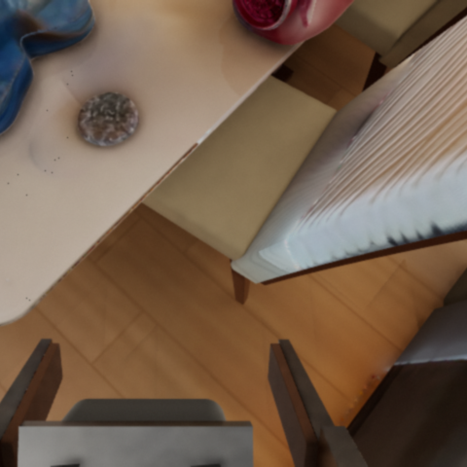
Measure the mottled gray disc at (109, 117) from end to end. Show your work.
Actual size ≈ 6.6 cm
Opposite edges: (79, 132), (135, 105)
Size in the image = √((135 - 79)² + (132 - 105)²) = 62 px
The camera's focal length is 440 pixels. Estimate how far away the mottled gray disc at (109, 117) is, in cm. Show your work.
Distance from the camera = focal length · actual size / size in the image = 440 · 6.6 / 62 = 46.8 cm
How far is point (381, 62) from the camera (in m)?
0.990
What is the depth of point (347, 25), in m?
0.988
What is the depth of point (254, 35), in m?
0.512
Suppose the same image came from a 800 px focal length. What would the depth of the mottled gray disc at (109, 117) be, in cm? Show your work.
Distance from the camera = focal length · actual size / size in the image = 800 · 6.6 / 62 = 85.2 cm
